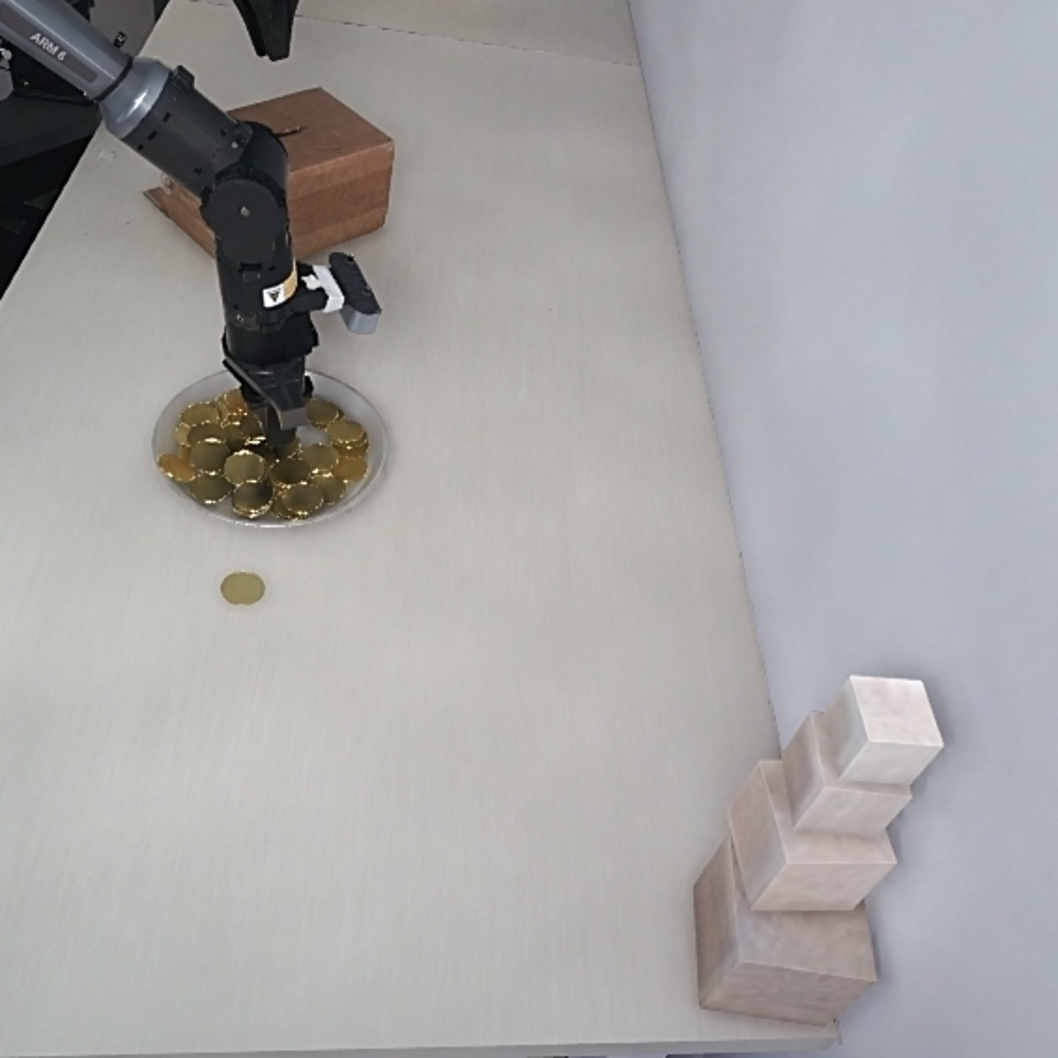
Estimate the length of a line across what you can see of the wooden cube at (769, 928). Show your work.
Real size: about 11.2 cm
Endpoints: (693, 917), (870, 944)
Apparent size = sqrt((870 - 693)^2 + (944 - 917)^2) = 179 px
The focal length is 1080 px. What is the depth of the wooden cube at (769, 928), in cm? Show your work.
Distance from the camera = focal length * real size / apparent size = 1080 * 11.2 / 179 = 67.6 cm
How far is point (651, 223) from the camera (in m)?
1.292
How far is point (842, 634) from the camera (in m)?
0.727
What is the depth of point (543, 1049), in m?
0.652
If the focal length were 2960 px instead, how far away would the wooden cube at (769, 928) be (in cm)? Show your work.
Distance from the camera = focal length * real size / apparent size = 2960 * 11.2 / 179 = 185.2 cm
